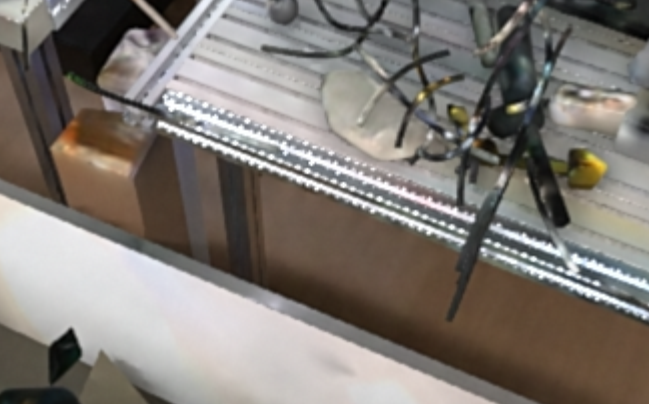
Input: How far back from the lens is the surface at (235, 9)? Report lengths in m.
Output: Its depth is about 1.042 meters.
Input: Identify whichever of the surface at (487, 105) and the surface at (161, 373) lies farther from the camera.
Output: The surface at (161, 373) is further away.
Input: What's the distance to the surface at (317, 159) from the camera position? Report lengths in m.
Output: Estimated at 0.939 meters.
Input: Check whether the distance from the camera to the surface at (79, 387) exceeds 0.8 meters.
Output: yes
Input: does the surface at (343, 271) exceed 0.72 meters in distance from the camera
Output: yes
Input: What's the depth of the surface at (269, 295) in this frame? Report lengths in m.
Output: I'd estimate 1.027 meters.
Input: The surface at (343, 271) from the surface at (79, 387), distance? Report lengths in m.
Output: Around 0.507 meters, point to point.
